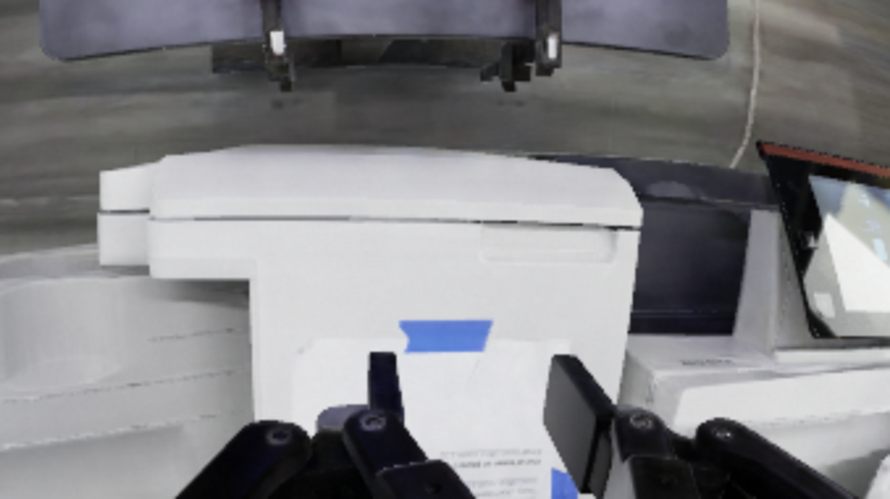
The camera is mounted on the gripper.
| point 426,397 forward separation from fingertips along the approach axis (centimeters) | 24.6 |
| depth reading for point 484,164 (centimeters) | 44.9 |
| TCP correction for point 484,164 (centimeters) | 6.4 to the right; 3.0 up |
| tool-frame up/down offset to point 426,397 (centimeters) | 13.0 down |
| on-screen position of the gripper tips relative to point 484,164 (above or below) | below |
